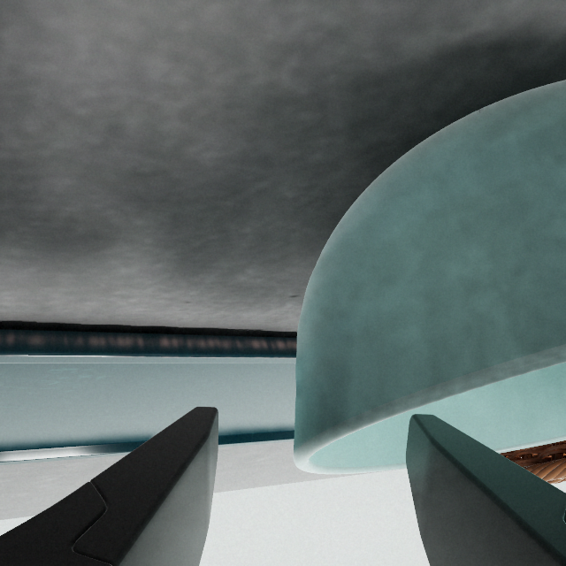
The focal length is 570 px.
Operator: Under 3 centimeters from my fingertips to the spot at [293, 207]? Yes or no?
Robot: no
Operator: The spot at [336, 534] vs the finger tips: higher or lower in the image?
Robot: lower
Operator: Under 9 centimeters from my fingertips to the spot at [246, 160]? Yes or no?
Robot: yes
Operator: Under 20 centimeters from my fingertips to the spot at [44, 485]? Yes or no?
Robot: no
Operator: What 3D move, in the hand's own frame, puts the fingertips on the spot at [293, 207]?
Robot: 0.3 centimeters to the left; 3.7 centimeters up; 4.2 centimeters forward
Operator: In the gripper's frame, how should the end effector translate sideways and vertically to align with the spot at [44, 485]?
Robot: 19.1 centimeters to the left; 21.8 centimeters down
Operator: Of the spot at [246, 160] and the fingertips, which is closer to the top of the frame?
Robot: the spot at [246, 160]
